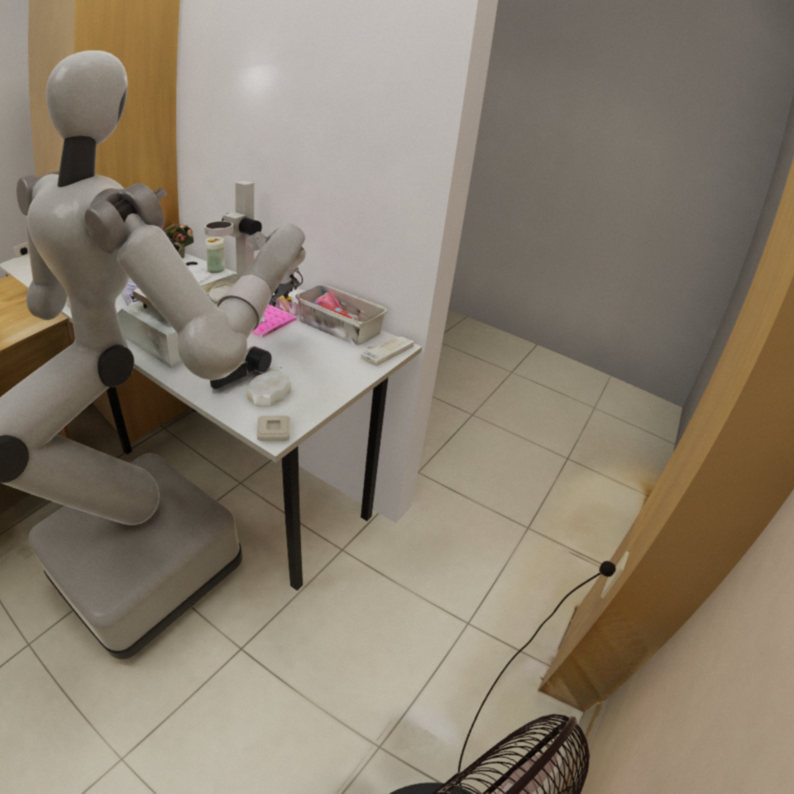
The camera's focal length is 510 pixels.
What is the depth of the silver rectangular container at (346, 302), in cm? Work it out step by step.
True span ~ 26.3 cm
Opposite edges: (296, 298), (381, 330)
Span in pixels = sqrt((381 - 296)**2 + (330 - 298)**2) = 91 px
Depth = focal length * true span / span in pixels = 510 * 26.3 / 91 = 147.4 cm
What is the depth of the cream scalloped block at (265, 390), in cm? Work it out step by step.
True span ~ 11.1 cm
Opposite edges: (248, 399), (290, 378)
Span in pixels = sqrt((290 - 248)**2 + (399 - 378)**2) = 47 px
Depth = focal length * true span / span in pixels = 510 * 11.1 / 47 = 120.4 cm
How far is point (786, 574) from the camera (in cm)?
60.2
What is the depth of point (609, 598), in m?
1.109
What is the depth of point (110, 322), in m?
1.046
